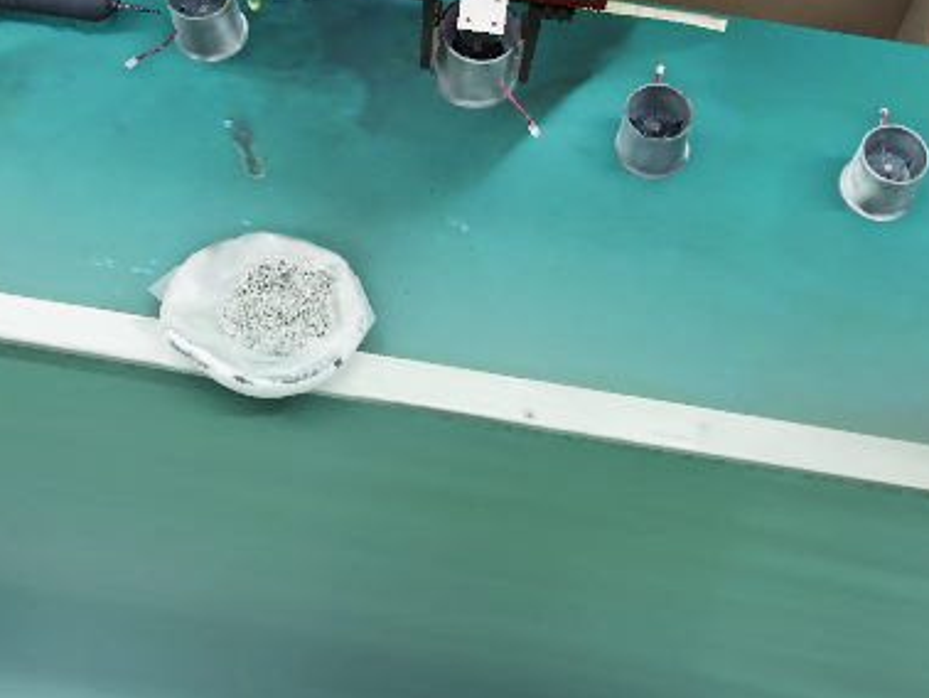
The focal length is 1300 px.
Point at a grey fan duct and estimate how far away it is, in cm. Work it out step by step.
Location: (895, 148)
Edges: (858, 216), (913, 131)
Size in pixels = sqrt((913 - 858)^2 + (216 - 131)^2) = 101 px
Real size ≈ 7.7 cm
Depth = focal length * real size / size in pixels = 1300 * 7.7 / 101 = 99.1 cm
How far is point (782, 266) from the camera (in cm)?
99.2
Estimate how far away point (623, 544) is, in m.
0.900
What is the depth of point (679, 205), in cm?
101.3
